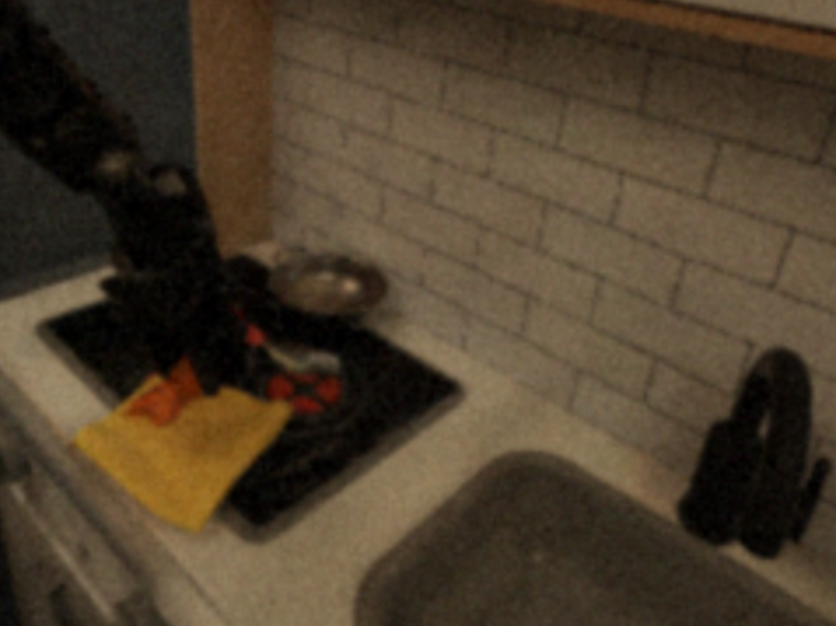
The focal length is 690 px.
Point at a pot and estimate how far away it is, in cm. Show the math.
Pixel: (306, 278)
Endpoints: (270, 284), (387, 296)
Size in pixels = sqrt((387 - 270)^2 + (296 - 284)^2) = 118 px
Physical size ≈ 9.8 cm
Distance from the camera = focal length * physical size / size in pixels = 690 * 9.8 / 118 = 57.3 cm
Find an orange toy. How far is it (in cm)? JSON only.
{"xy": [173, 393], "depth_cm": 40.7}
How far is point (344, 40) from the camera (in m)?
0.556
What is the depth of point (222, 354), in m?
0.394
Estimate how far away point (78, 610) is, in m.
0.497
